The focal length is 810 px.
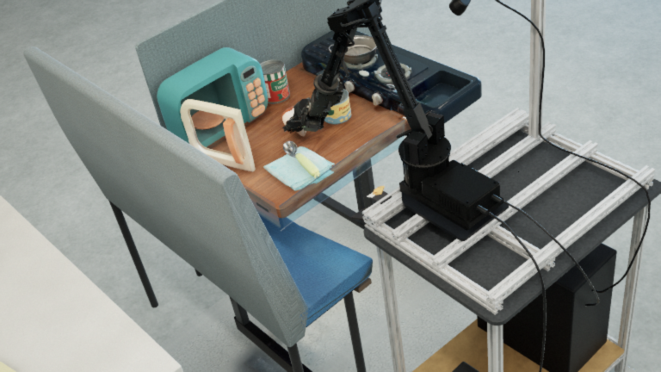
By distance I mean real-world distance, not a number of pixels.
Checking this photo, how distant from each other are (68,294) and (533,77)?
3.230 ft

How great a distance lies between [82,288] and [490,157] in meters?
0.869

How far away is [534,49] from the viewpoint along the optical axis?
5.181ft

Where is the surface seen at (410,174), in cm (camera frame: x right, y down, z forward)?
(15.4, -2.2, 155.1)

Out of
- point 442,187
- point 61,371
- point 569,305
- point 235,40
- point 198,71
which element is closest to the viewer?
point 61,371

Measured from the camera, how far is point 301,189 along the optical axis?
1.678 meters

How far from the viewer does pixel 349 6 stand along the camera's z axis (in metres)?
1.422

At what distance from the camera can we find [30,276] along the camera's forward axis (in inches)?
60.61

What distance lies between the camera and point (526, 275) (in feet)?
4.629

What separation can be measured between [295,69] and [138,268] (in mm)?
761

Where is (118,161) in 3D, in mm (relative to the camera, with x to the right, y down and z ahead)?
(-468, -54, 1793)

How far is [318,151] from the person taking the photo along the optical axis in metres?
1.773

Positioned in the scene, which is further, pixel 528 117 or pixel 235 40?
pixel 235 40

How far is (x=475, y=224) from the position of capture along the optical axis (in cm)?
151.1

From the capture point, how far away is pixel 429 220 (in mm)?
1541

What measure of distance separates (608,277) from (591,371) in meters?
0.247

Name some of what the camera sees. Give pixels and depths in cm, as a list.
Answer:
- spoon (287, 148): 177.8 cm

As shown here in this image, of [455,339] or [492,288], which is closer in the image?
[492,288]
